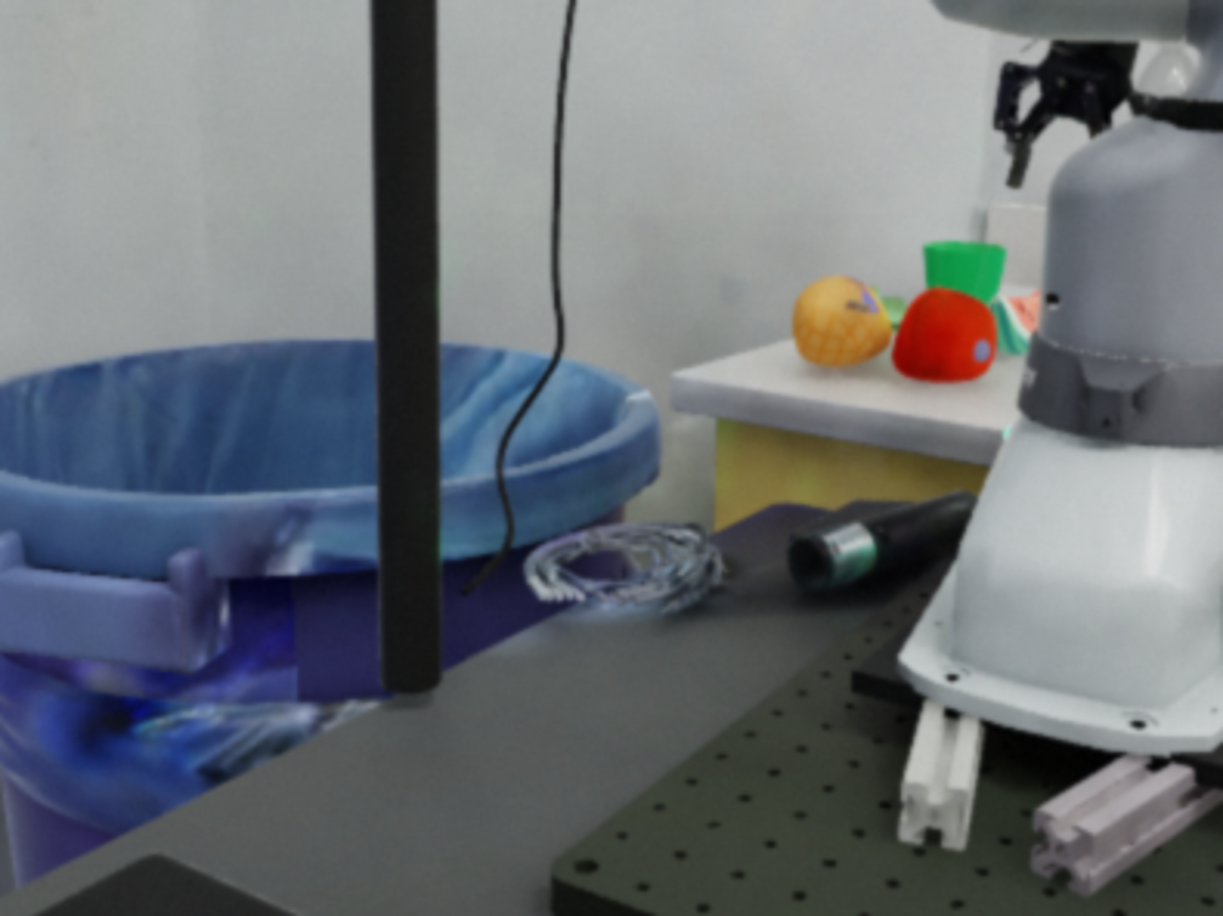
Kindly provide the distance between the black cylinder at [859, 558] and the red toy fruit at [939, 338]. 30.0 cm
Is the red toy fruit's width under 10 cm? yes
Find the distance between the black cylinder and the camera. 86.5 cm
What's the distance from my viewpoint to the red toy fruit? 111.6 cm
